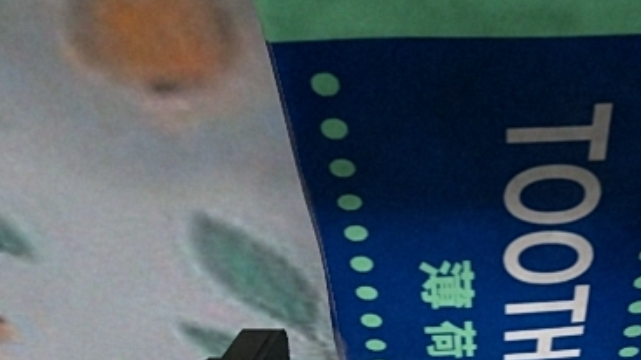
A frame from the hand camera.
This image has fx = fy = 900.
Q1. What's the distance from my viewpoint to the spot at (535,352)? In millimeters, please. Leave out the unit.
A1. 137

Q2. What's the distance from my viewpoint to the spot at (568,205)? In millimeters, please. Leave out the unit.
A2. 112

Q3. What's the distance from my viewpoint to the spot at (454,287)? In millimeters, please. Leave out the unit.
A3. 125

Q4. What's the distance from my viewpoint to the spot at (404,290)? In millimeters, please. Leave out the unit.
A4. 127

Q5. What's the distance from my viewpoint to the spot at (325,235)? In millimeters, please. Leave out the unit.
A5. 120

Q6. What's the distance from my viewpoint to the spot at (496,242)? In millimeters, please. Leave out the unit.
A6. 118

